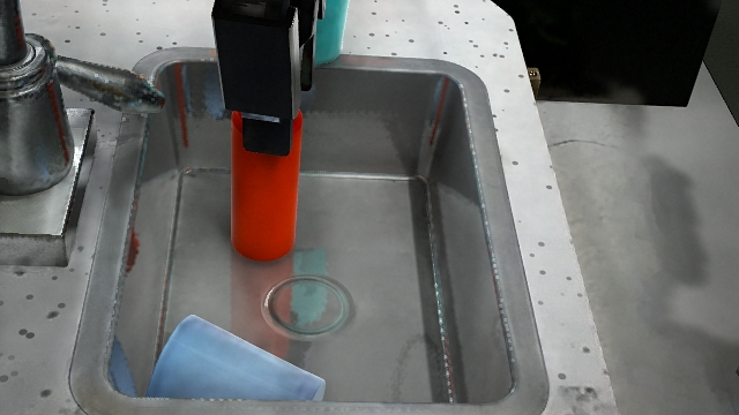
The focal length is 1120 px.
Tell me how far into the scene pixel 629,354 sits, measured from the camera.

Roughly 1.223 m.

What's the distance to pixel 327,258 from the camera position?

The camera is 0.584 m from pixel 327,258.

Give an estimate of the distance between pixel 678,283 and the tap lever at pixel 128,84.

Roughly 0.940 m in a straight line.

